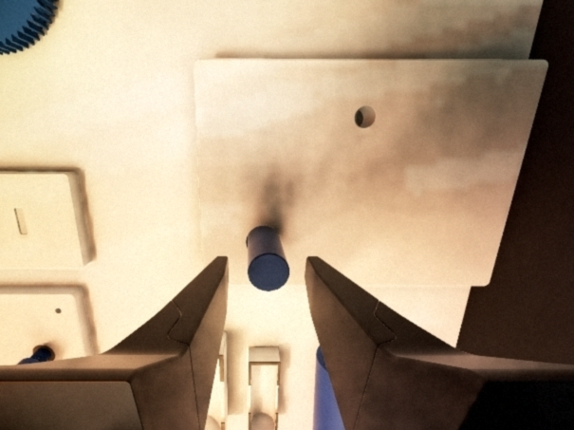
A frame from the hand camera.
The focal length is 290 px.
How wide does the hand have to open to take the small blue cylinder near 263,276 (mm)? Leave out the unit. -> 15
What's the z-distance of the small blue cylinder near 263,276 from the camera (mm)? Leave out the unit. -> 110
